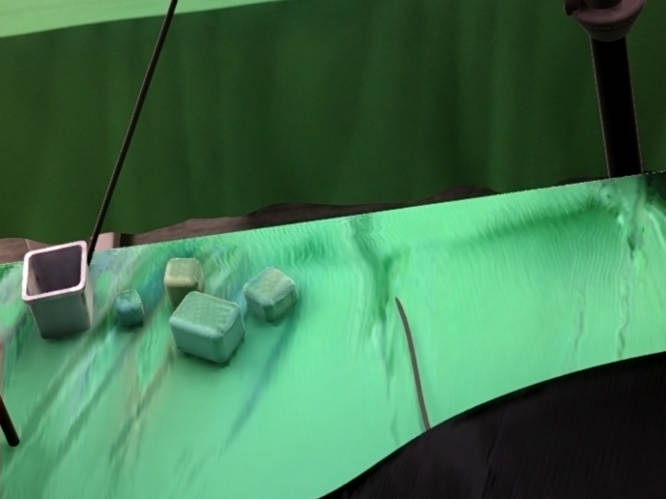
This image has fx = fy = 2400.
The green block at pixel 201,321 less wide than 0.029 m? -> No
